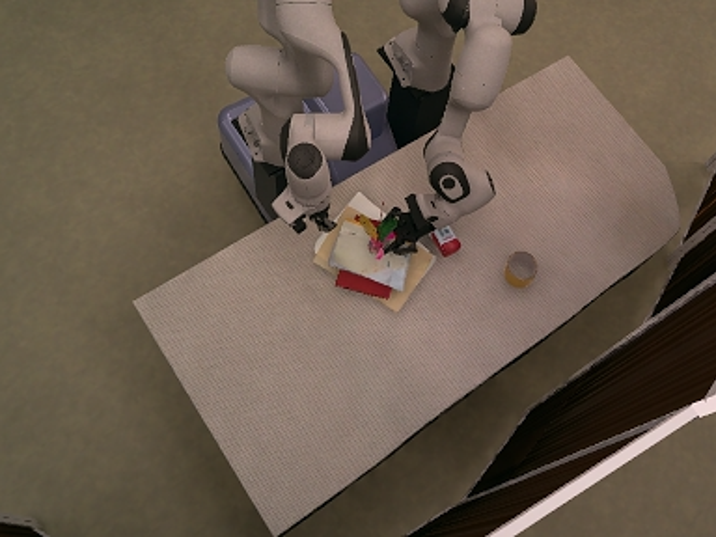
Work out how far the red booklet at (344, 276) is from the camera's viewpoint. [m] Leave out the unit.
1.92

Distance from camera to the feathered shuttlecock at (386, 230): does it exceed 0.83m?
yes

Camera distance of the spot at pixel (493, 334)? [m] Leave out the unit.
1.91

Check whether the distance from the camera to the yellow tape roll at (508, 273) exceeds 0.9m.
yes

